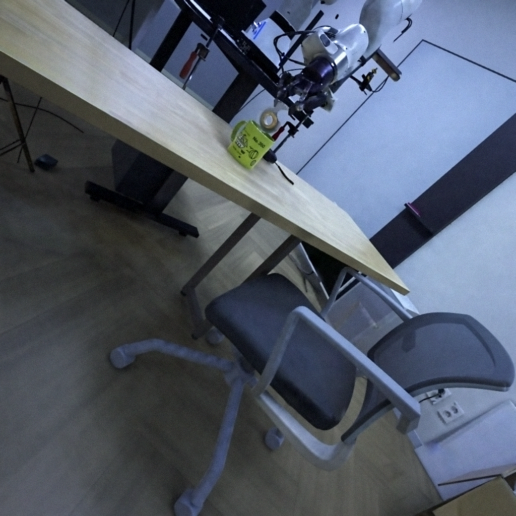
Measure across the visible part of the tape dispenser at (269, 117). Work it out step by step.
True span ≈ 8.6 cm
Edge pixels: (262, 131), (279, 100)
Span in the image = √((279 - 262)² + (131 - 100)²) = 35 px
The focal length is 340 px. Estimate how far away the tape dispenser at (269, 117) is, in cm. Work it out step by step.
Distance from the camera = focal length × true span / span in the image = 340 × 8.6 / 35 = 83.5 cm
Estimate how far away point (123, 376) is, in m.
1.028
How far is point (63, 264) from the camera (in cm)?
115.7
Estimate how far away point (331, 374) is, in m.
0.934
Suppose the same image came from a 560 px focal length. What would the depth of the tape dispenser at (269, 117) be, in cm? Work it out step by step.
Distance from the camera = focal length × true span / span in the image = 560 × 8.6 / 35 = 137.6 cm
